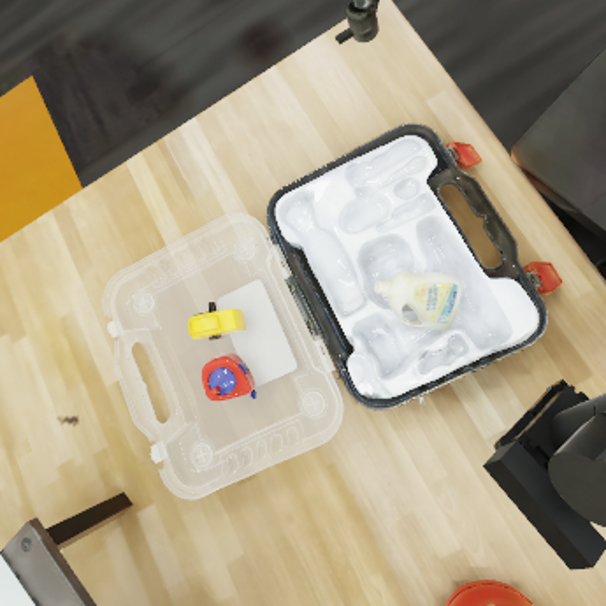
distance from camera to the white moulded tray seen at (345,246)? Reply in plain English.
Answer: Measured from the camera, the white moulded tray seen at (345,246) is 674mm away.
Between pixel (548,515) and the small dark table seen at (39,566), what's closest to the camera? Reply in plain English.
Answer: Of pixel (548,515) and the small dark table seen at (39,566), the shallower in depth is pixel (548,515).
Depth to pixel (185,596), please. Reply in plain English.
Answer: The camera is separated from pixel (185,596) by 729mm.
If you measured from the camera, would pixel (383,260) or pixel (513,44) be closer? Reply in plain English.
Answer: Comparing pixel (383,260) and pixel (513,44), the smaller distance from the camera belongs to pixel (383,260).
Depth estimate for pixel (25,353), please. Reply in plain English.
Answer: From the lens, pixel (25,353) is about 797mm away.
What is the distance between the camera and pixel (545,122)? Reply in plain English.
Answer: Seen from the camera, pixel (545,122) lies at a depth of 683mm.
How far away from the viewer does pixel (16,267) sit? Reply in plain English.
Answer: Along the camera's viewing axis, pixel (16,267) is 812mm out.
